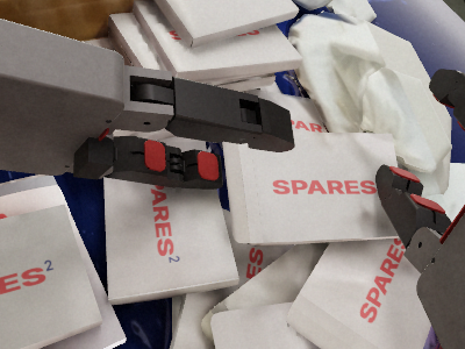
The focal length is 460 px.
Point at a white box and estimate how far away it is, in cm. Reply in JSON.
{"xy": [134, 45], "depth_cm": 58.1}
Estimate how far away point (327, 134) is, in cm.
58.4
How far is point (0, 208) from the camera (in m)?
0.504
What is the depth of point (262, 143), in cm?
45.2
